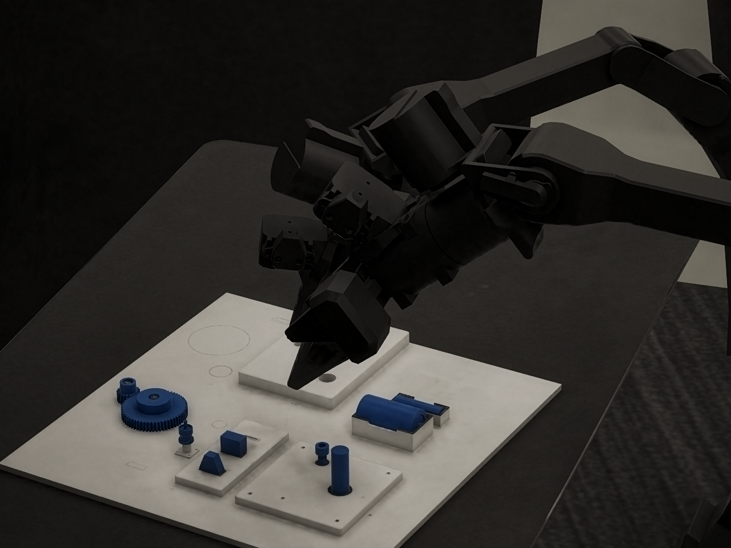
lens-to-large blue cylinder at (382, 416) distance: 2.43 meters
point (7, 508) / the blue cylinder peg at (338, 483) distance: 0.30 meters
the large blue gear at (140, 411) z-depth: 2.47 meters
